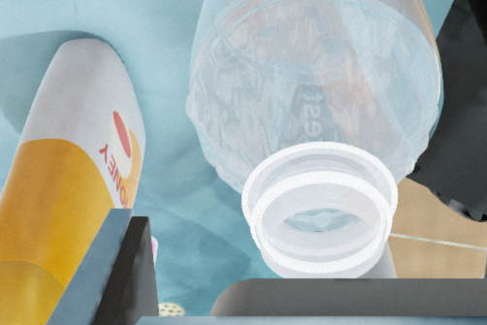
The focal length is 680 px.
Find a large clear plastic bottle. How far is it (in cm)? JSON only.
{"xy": [320, 77], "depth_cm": 17.2}
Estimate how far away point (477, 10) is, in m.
0.486
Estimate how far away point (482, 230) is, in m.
1.166
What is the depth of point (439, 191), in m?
0.732
